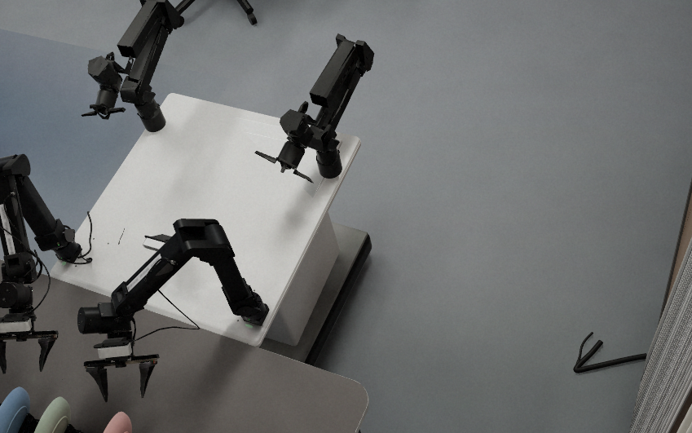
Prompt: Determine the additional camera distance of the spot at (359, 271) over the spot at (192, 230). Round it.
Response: 116cm

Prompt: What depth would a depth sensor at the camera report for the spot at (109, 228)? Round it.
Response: 244cm

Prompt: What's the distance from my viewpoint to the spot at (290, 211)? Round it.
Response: 238cm

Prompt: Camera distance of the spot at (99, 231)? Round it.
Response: 244cm

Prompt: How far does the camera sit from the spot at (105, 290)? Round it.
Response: 232cm

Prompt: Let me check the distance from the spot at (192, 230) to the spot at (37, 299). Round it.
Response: 72cm

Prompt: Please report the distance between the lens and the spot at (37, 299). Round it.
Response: 234cm

